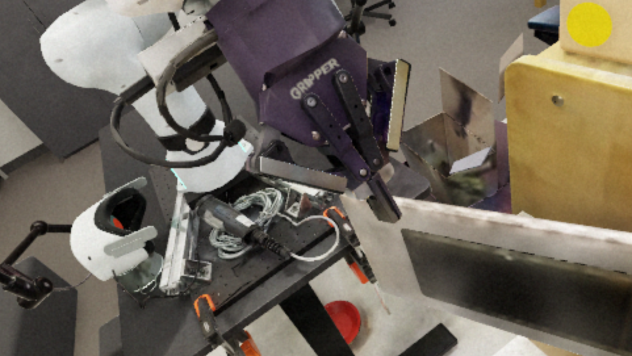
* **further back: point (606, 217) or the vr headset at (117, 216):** The vr headset at (117, 216)
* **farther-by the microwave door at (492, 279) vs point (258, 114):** 8cm
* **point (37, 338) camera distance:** 152cm
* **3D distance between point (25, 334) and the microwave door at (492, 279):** 177cm
